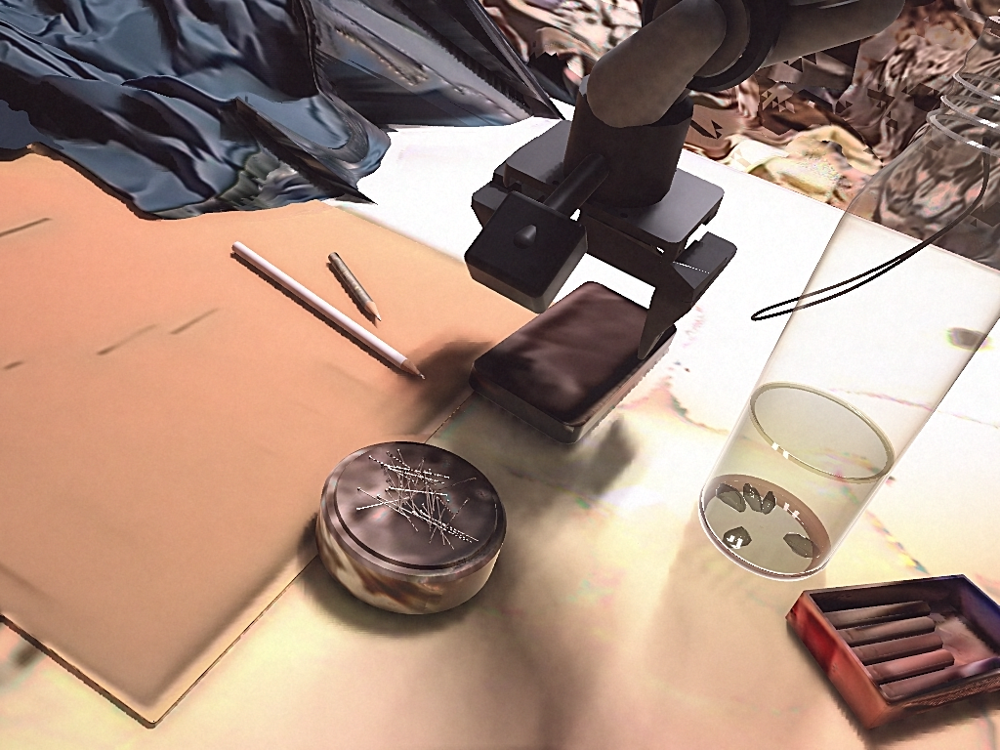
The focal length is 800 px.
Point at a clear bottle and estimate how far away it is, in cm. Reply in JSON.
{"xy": [894, 361], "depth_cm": 32.5}
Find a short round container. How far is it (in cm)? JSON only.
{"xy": [415, 542], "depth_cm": 33.8}
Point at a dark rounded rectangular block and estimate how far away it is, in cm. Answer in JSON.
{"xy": [544, 355], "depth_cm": 49.6}
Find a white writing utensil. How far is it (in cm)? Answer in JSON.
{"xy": [391, 353], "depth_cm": 47.4}
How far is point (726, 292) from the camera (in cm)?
66.5
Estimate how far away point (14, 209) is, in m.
0.52
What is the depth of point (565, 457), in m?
0.45
